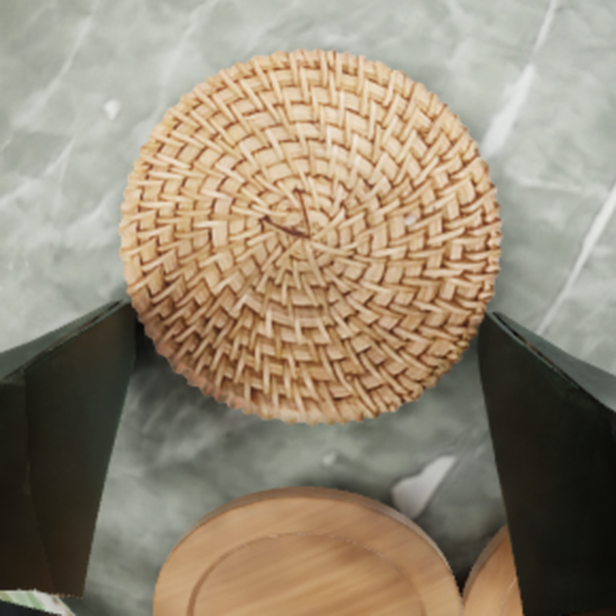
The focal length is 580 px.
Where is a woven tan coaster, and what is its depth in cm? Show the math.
Pixel: (300, 281)
Edges: (121, 236), (503, 236)
Apparent size = 503 − 121 = 382 px
Physical size ≈ 10.0 cm
Distance = focal length × physical size / apparent size = 580 × 10.0 / 382 = 15.2 cm
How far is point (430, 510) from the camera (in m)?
0.152
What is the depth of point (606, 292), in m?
0.153
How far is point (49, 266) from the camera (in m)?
0.149
